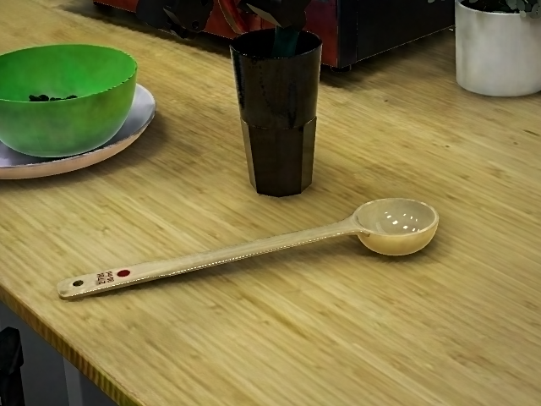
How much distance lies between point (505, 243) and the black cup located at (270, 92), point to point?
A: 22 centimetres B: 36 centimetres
A

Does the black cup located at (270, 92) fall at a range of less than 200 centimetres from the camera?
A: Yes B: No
A

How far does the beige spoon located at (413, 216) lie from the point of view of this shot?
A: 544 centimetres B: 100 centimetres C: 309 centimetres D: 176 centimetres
B

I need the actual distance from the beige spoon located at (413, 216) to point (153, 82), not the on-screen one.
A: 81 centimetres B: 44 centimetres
B

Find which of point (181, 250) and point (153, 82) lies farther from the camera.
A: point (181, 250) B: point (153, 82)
B

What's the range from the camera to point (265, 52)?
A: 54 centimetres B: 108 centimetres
B

